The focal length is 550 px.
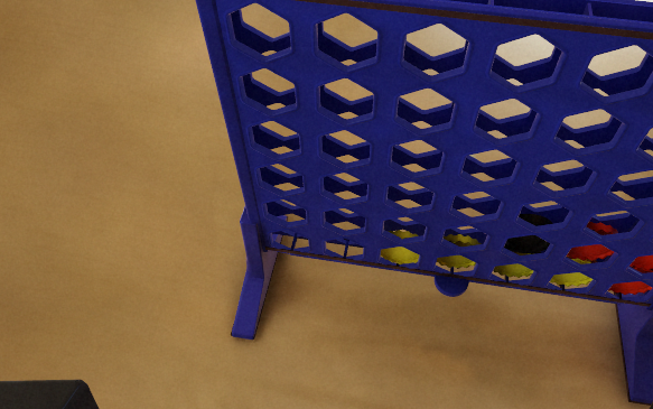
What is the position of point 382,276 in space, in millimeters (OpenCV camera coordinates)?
(41, 53, 402)

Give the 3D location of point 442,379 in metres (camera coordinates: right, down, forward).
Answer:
(0.077, 0.114, 0.358)

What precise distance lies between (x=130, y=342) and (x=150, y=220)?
99 millimetres

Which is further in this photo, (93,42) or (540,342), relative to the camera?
(93,42)

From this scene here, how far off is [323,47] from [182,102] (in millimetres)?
308

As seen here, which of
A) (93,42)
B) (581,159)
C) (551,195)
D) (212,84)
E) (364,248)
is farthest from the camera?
(93,42)

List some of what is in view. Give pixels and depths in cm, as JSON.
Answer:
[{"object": "blue gameboard", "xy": [509, 20], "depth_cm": 19.0}]

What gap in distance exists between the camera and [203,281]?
40.3cm

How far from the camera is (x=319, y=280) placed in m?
0.401

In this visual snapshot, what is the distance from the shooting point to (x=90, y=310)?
392 mm

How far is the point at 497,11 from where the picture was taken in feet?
0.615

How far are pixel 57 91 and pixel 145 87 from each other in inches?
3.15

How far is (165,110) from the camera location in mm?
503

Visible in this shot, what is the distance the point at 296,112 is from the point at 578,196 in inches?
5.56

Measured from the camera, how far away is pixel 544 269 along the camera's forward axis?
1.041 ft

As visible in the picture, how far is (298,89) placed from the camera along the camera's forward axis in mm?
237

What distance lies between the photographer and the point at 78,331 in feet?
1.257

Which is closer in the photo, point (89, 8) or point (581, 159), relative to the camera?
point (581, 159)
